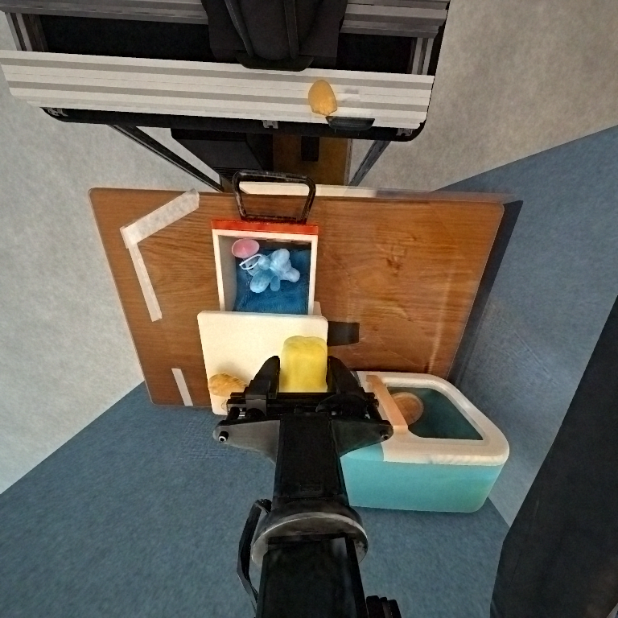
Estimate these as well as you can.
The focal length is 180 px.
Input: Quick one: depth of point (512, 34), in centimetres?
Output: Its depth is about 65.5 cm.
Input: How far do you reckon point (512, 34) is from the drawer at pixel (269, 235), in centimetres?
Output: They're about 129.3 cm apart.
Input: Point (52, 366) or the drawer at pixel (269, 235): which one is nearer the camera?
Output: Closer: the drawer at pixel (269, 235)
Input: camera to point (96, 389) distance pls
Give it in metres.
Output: 1.201 m or so.
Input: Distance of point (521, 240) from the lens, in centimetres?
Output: Looks like 25.9 cm.
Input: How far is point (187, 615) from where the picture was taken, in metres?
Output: I'd say 0.168 m.
